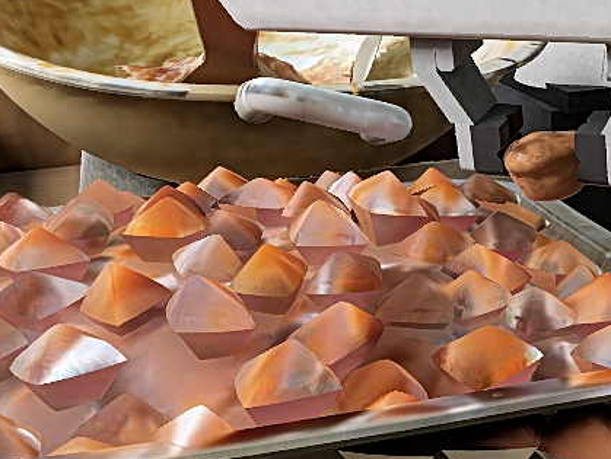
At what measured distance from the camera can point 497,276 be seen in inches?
13.68

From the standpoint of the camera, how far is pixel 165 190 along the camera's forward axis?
0.426 metres

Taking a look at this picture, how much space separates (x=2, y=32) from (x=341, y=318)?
498 mm

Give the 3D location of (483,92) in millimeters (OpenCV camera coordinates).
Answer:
(54, -42, 337)

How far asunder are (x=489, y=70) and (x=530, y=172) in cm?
29.6

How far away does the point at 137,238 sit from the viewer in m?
0.377

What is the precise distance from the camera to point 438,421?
26.7 cm

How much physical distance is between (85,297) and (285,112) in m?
0.176

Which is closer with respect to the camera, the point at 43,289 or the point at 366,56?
the point at 43,289

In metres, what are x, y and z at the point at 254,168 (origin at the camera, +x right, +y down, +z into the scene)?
(-0.028, -0.033, 0.612)

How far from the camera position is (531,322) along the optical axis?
323 mm

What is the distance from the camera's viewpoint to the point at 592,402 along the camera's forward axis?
0.890 feet

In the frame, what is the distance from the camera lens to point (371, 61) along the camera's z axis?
0.790 meters

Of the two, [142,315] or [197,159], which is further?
[197,159]

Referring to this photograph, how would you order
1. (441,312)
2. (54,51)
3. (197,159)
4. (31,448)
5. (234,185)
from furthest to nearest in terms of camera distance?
(54,51) → (197,159) → (234,185) → (441,312) → (31,448)

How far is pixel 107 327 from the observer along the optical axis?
334 mm

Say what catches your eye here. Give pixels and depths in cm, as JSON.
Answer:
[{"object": "white orange faceted chunk", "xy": [51, 363], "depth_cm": 29.7}]

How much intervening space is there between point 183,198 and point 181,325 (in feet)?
0.398
